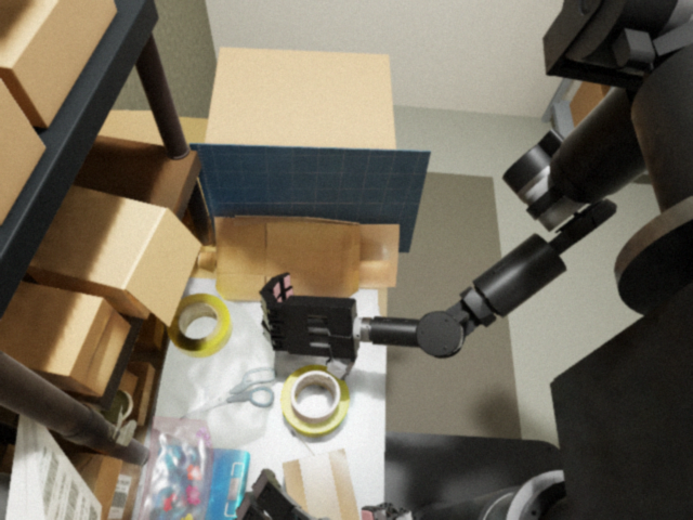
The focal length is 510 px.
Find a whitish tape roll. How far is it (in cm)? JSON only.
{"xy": [306, 418], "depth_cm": 96.4}
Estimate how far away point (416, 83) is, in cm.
239.7
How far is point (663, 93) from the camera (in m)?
0.407
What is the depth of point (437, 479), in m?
1.304
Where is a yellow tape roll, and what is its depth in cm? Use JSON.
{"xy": [218, 307], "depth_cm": 105.3}
